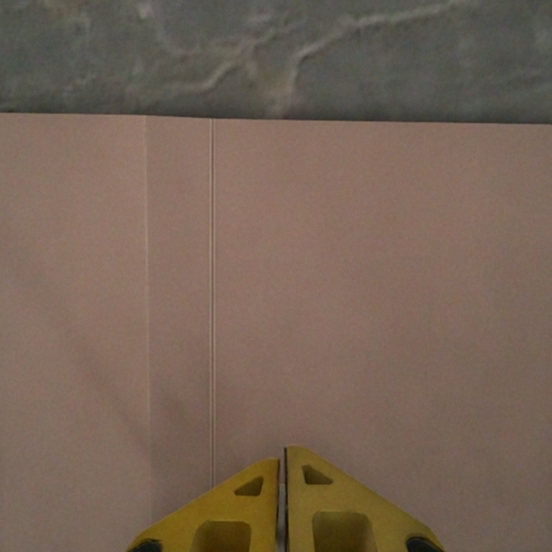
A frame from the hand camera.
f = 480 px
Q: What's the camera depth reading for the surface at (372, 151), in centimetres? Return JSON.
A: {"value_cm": 13.6}
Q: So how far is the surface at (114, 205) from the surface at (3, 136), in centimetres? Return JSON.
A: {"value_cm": 3.4}
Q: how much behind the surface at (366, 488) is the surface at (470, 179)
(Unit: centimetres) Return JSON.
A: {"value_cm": 4.6}
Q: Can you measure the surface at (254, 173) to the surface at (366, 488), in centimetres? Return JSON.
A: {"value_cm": 8.5}
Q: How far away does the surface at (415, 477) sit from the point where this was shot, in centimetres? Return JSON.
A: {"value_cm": 14.2}
